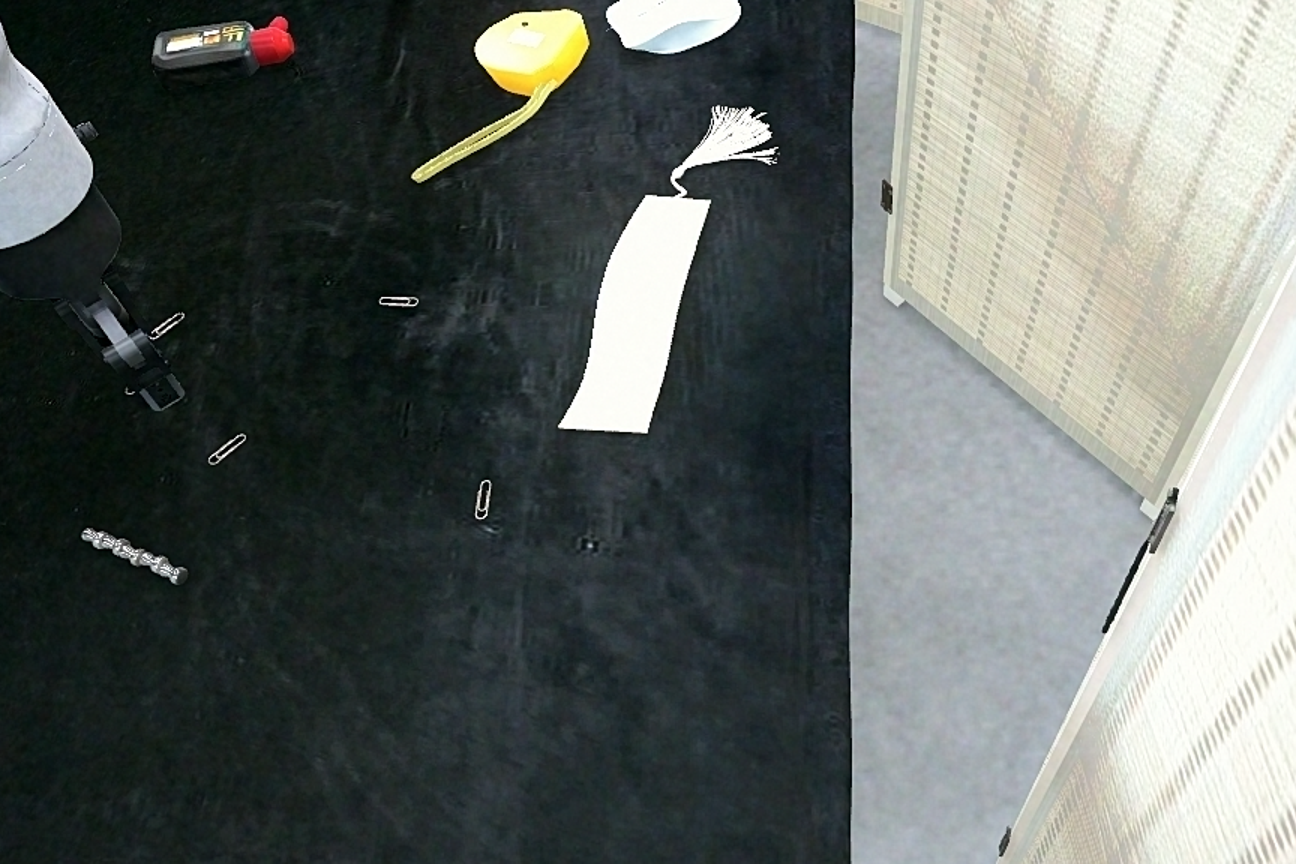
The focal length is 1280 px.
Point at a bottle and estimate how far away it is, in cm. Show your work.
Position in the image: (180, 60)
Edge pixels: (151, 62), (251, 48)
Apparent span = sqrt((251 - 151)^2 + (62 - 48)^2) = 101 px
True span: about 7.9 cm
Depth = focal length * true span / apparent span = 1280 * 7.9 / 101 = 100.1 cm
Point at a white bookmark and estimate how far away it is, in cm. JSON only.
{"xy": [602, 395], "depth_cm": 84.7}
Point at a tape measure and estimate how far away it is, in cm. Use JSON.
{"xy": [531, 57], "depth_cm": 100.1}
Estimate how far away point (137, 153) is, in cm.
101.2
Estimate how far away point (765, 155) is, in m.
0.969
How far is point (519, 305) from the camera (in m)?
0.901
